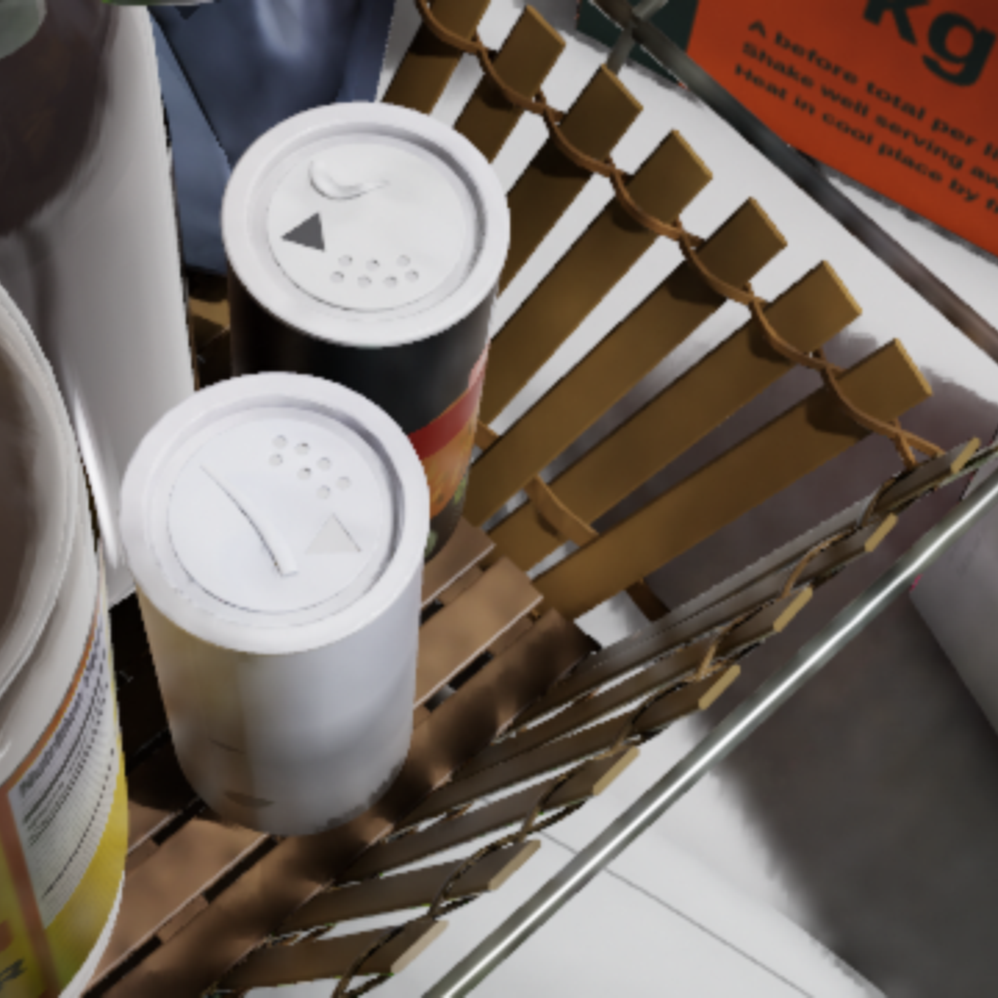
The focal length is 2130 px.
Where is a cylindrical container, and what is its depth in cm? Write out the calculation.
Pixel: (270, 774)
Edges: (166, 716), (415, 689)
Size in the image = sqrt((415 - 166)**2 + (716 - 689)**2) = 250 px
True size ~ 3.9 cm
Distance from the camera = focal length * true size / size in the image = 2130 * 3.9 / 250 = 33.2 cm
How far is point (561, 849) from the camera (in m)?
0.378
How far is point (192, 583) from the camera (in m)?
0.287
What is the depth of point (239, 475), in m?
0.293
